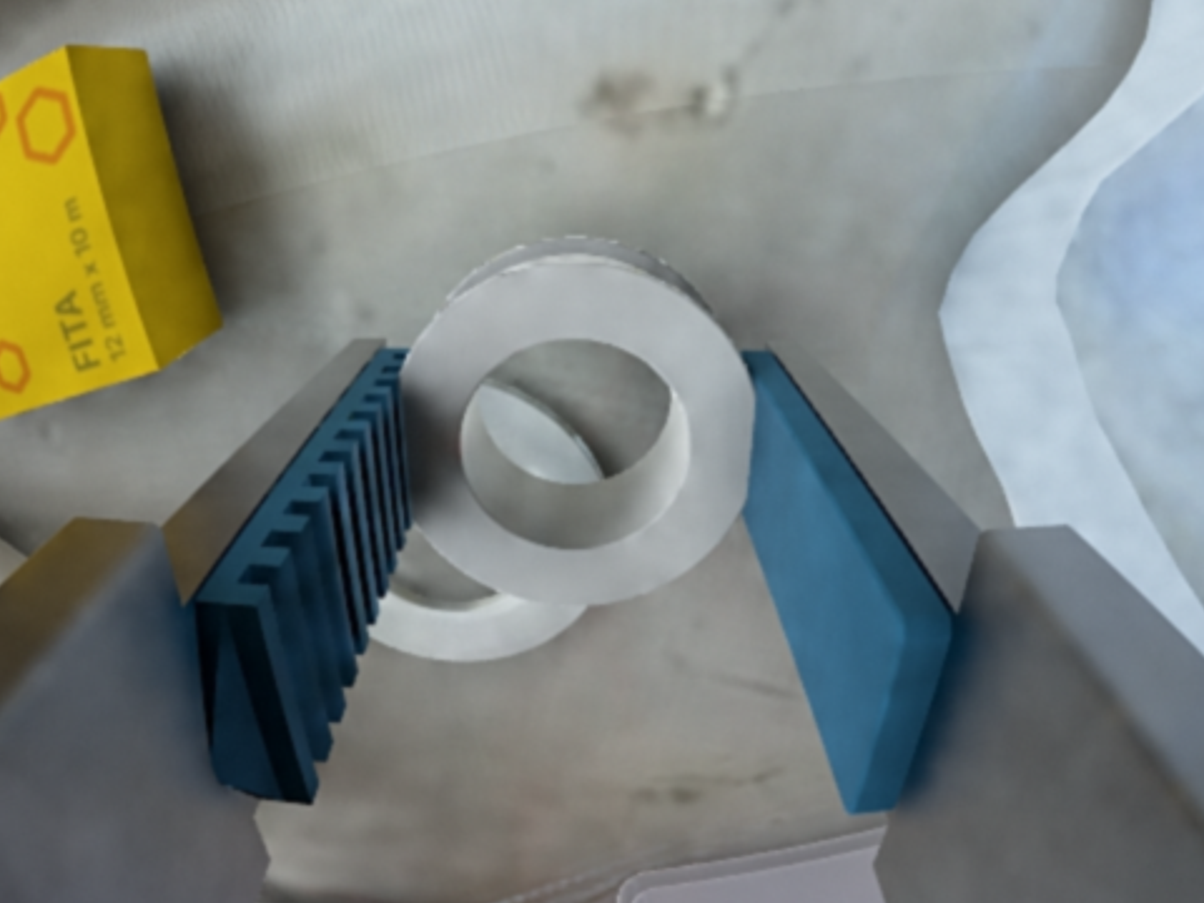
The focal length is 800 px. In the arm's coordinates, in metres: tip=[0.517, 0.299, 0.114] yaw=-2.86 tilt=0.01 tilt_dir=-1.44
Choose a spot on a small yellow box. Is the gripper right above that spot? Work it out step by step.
Small yellow box: pixel (61, 242)
Spot straight below the gripper: (576, 341)
Offset right in the picture ≈ -0.066 m
Offset up in the picture ≈ 0.020 m
Picture right, in the arm's axes = (cos(yaw), sin(yaw)) = (cos(-2.86), sin(-2.86)) = (-0.961, -0.278)
Picture up, in the arm's axes = (-sin(yaw), cos(yaw)) = (0.278, -0.961)
Move = offset right × picture right + offset up × picture up = -0.066 × (-0.961, -0.278) + 0.020 × (0.278, -0.961) = (0.069, -0.001) m
Target = tip + move = (0.517, 0.299) + (0.069, -0.001) = (0.586, 0.298) m
Distance to move = √(0.069² + (-0.001)²) = 0.069 m
Lined up (within 0.02 m)? 0.069 ≥ 0.02, so no
